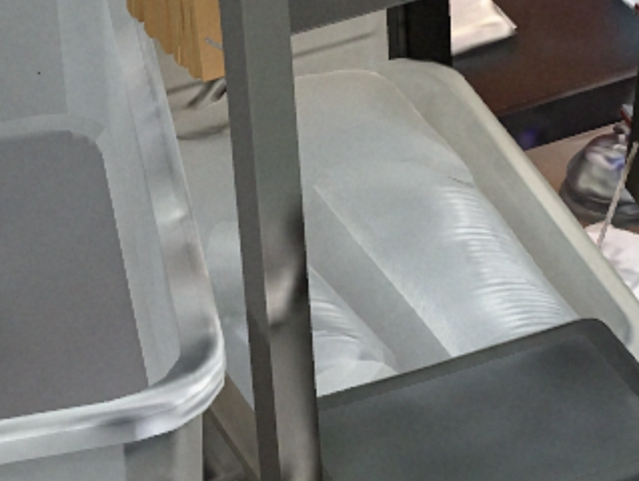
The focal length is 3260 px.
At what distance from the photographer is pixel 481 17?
2.50m

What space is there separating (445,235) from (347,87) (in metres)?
0.18

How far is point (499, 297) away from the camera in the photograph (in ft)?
6.82

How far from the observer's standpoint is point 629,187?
7.374 feet

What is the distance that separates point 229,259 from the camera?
2164mm

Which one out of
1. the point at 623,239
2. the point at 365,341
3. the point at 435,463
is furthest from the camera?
the point at 623,239

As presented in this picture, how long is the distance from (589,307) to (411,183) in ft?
0.50

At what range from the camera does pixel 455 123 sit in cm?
228.7

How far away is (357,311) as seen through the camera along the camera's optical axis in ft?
7.05

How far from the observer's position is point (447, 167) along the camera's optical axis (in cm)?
218.8

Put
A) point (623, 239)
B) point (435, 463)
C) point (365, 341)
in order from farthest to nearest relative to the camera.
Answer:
point (623, 239), point (365, 341), point (435, 463)

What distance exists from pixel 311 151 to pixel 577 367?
34.1cm

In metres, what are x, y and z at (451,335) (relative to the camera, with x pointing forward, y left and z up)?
(2.070, -0.084, -0.061)

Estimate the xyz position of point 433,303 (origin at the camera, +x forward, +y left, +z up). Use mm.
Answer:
(2094, -73, -41)

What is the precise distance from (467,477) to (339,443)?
0.08 meters

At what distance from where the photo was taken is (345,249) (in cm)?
216.3

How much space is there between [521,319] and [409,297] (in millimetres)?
86

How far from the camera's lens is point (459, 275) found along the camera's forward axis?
210.1cm

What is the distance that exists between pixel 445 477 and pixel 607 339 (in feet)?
0.53

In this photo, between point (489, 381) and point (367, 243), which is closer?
point (489, 381)

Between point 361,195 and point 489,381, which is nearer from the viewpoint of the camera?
point 489,381

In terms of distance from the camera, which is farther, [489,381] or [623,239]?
[623,239]

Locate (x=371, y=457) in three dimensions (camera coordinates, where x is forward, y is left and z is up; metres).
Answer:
(1.889, -0.030, -0.126)
